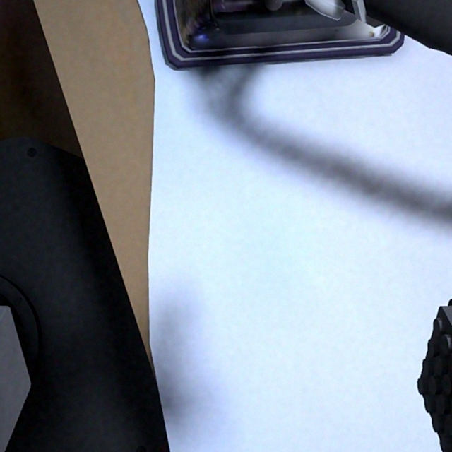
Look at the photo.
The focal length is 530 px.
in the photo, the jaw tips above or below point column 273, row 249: below
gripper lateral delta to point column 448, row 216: 131 mm right
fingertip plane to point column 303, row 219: 184 mm
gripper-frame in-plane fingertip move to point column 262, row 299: 22 mm right, 128 mm down
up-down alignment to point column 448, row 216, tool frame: 88 mm down
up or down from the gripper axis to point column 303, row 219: down
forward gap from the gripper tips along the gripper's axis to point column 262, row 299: 156 mm
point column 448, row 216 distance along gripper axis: 184 mm
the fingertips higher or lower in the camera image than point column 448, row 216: lower
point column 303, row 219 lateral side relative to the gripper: right
